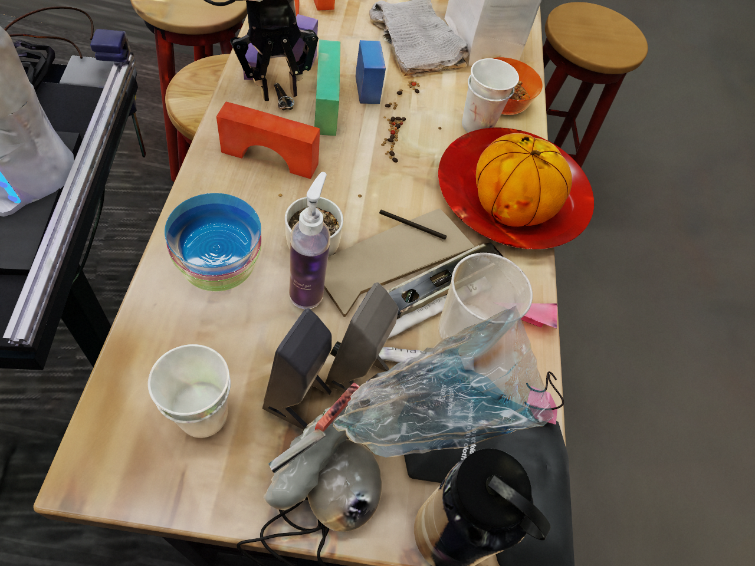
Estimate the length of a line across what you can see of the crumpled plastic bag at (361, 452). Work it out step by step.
Actual span ~ 30.2 cm
Edge pixels: (268, 504), (535, 356)
Span in pixels = sqrt((535 - 268)**2 + (504 - 356)**2) = 305 px
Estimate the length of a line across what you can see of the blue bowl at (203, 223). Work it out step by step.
Actual span ~ 11.8 cm
Edge pixels: (164, 234), (260, 234)
Span in pixels = 260 - 164 = 96 px
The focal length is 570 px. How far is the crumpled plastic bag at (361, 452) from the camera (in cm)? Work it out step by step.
Depth = focal length * actual span / span in pixels = 570 * 30.2 / 305 = 56.4 cm
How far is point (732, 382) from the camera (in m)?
1.979
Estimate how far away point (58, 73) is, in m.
1.018
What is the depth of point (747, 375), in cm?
200.4
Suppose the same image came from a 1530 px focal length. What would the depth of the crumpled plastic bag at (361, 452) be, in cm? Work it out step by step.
Depth = focal length * actual span / span in pixels = 1530 * 30.2 / 305 = 151.5 cm
